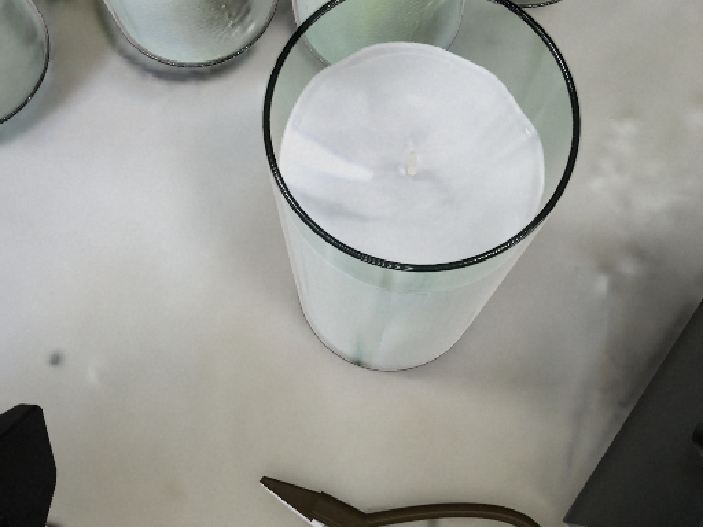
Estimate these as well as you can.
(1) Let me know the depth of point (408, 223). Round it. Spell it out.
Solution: Twenty-one centimetres
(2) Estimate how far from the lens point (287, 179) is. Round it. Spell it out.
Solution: Twenty-one centimetres
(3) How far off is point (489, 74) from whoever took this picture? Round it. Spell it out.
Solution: Twenty-two centimetres
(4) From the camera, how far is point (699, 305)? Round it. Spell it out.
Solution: Thirty-two centimetres
